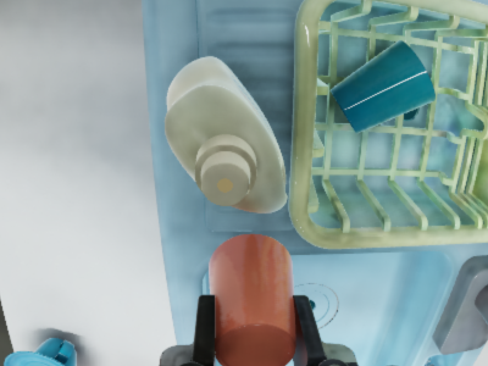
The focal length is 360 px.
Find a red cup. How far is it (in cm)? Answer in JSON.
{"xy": [249, 273], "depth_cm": 14.3}
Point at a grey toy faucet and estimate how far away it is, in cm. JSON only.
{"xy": [473, 311], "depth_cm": 21.0}
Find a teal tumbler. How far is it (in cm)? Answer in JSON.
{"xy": [388, 96], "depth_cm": 17.4}
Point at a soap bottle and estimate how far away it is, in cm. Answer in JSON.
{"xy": [190, 99], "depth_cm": 9.6}
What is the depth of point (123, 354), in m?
0.398
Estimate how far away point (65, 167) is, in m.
0.287
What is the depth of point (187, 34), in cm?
14.8
